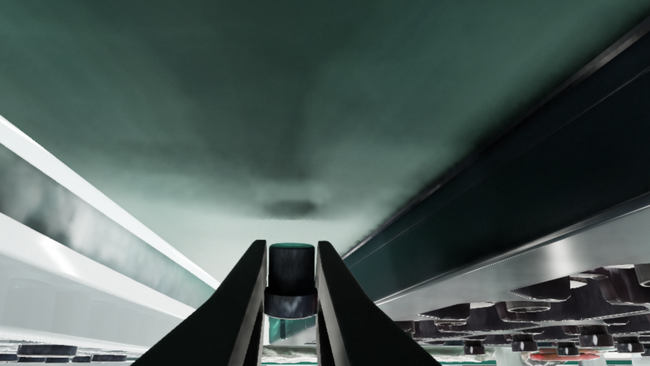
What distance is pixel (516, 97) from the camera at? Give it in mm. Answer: About 70 millimeters
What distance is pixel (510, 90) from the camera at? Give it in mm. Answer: About 68 millimeters
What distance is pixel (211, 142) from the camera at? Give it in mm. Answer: About 82 millimeters
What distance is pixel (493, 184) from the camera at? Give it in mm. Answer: About 82 millimeters
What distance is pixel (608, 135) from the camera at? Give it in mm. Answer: About 60 millimeters
